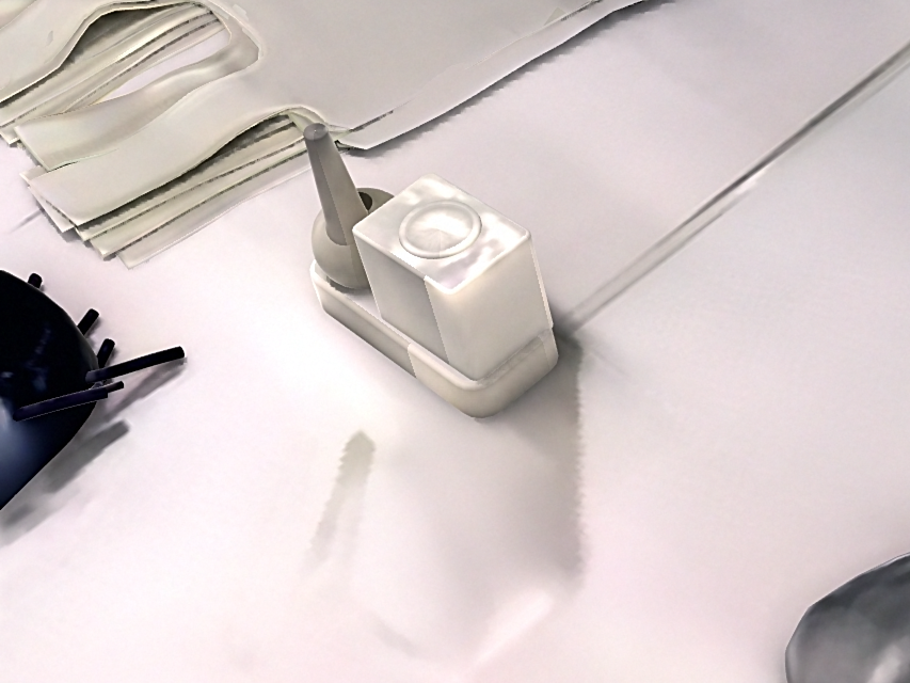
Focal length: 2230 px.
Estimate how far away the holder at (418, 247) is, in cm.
178.6
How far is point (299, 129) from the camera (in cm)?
204.8
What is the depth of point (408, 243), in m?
1.728
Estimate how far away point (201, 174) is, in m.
2.030
